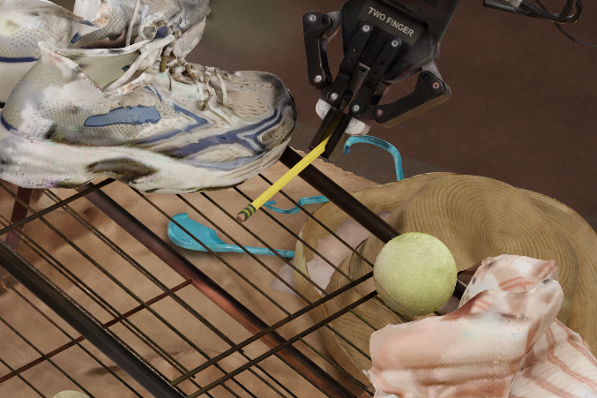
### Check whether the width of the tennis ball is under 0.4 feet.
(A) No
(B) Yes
(B)

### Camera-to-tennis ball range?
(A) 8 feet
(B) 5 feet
(A)

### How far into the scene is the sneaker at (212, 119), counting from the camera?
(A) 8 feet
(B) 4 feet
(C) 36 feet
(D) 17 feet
(A)

